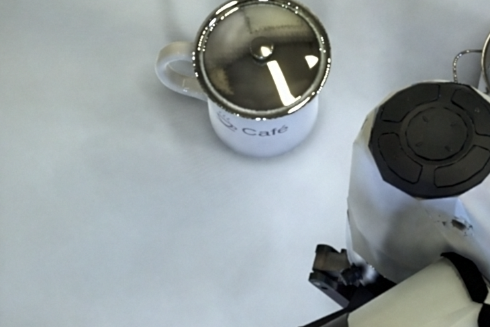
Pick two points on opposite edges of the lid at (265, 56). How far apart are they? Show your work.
Physical size ≈ 9.8 cm
Edges: (191, 56), (331, 56)
Size in the image = 331 - 191 = 140 px
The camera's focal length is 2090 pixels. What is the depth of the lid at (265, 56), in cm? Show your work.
Depth = focal length · physical size / size in the image = 2090 · 9.8 / 140 = 146.3 cm
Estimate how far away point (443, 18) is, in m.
1.592
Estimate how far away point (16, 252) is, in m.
1.515
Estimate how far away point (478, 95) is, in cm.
108.7
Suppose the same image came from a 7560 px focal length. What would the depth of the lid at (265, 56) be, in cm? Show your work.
Depth = focal length · physical size / size in the image = 7560 · 9.8 / 140 = 529.2 cm
